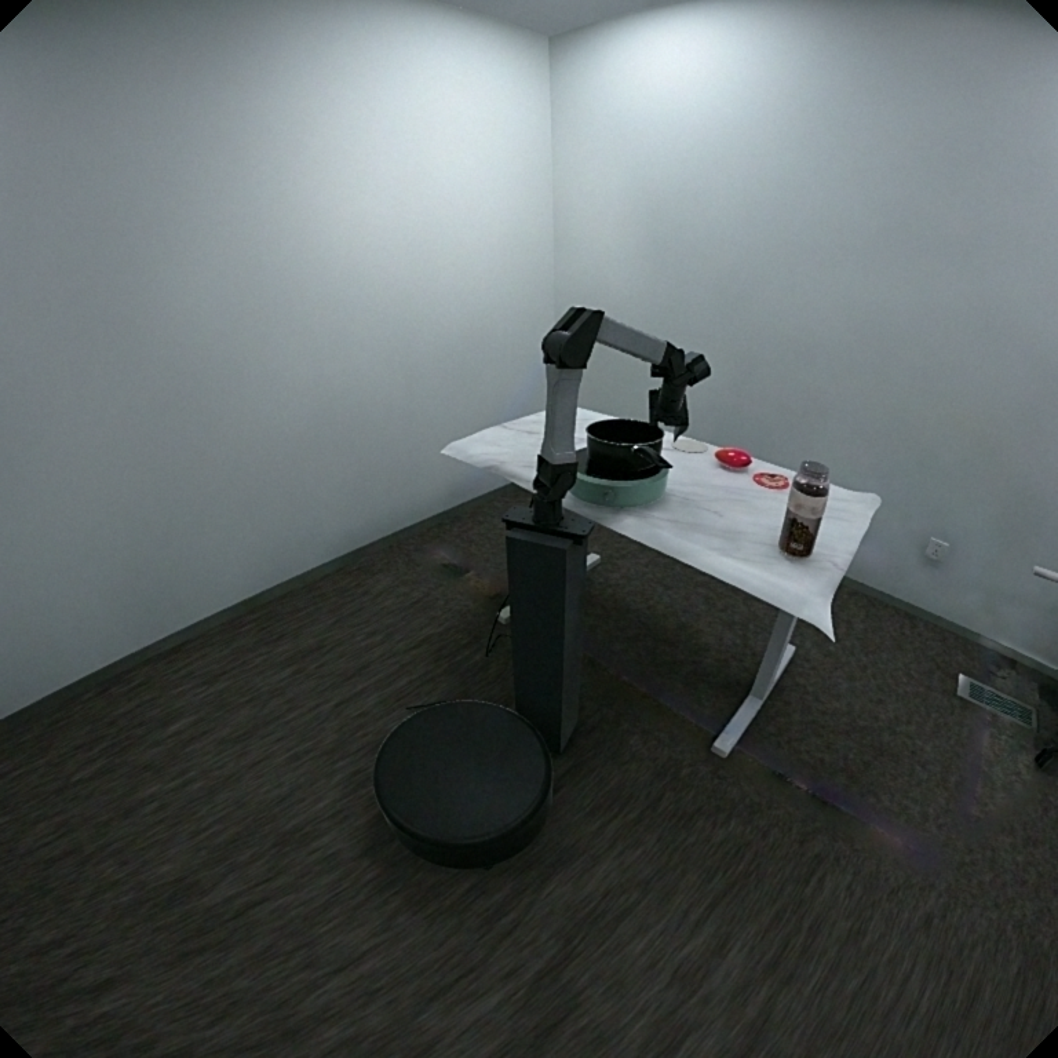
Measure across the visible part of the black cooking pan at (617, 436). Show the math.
Physical size: about 18.4 cm
Opposite edges: (586, 444), (662, 444)
Size in pixels = 662 - 586 = 76 px
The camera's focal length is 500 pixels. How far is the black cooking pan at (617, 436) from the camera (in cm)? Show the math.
Depth = focal length * physical size / size in pixels = 500 * 18.4 / 76 = 121.1 cm
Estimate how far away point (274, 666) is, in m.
1.686
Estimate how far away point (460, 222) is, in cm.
205.2
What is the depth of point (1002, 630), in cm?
147.0
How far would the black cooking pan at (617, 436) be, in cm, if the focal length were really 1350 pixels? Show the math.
Depth = focal length * physical size / size in pixels = 1350 * 18.4 / 76 = 326.8 cm
